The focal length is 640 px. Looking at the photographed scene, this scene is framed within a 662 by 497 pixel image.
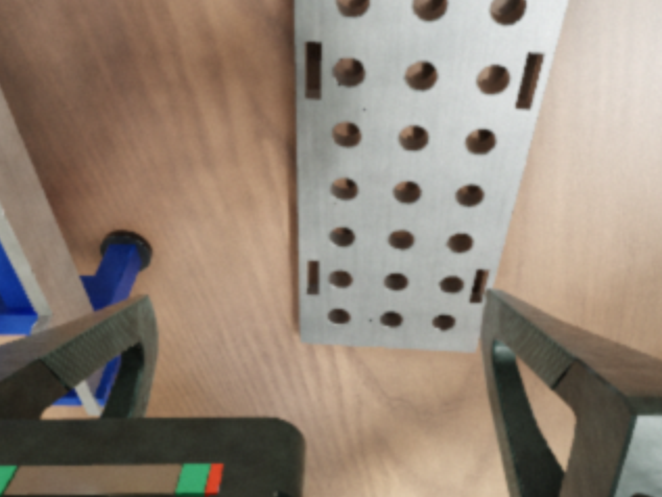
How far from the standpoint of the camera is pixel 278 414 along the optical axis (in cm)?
36.1

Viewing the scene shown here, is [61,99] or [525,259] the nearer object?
[61,99]

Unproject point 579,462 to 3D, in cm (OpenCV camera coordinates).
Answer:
(4.5, 3.8, 11.3)

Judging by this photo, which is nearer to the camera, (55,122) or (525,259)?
(55,122)

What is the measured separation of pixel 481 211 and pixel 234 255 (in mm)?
108

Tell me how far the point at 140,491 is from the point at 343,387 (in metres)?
0.264

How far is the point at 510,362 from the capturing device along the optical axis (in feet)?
0.535

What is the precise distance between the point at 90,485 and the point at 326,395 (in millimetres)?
269

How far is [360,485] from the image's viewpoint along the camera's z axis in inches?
16.07

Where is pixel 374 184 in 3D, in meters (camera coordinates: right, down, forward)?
(0.017, -0.024, 0.241)

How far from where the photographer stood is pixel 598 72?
21.6 cm

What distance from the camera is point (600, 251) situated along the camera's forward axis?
0.268 meters

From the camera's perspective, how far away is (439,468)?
39.0 centimetres

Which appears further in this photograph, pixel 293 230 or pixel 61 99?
pixel 293 230

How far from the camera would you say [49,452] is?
90 millimetres

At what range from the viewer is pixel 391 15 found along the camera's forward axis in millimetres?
198

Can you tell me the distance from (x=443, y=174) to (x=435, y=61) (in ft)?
0.148

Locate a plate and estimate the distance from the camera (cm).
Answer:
(506, 40), 20.1 cm
